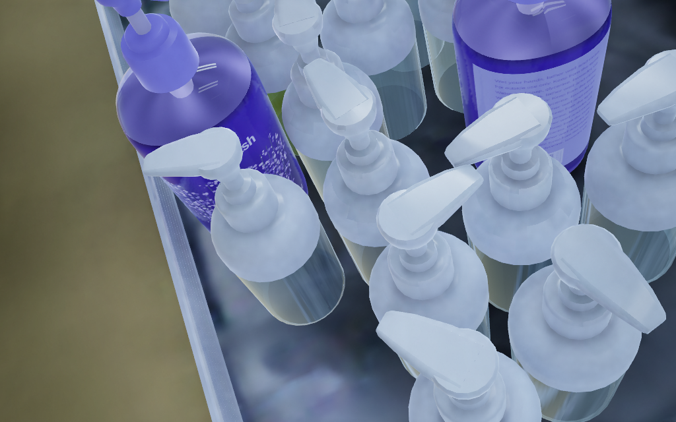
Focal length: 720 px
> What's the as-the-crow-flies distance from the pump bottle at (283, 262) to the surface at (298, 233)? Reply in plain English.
I get 16 mm.
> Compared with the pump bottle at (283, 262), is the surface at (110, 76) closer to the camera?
No.
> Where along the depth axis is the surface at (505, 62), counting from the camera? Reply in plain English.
I'd estimate 330 mm.
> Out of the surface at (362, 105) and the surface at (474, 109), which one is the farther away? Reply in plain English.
Probably the surface at (474, 109).
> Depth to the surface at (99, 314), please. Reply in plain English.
I'd say 395 mm.
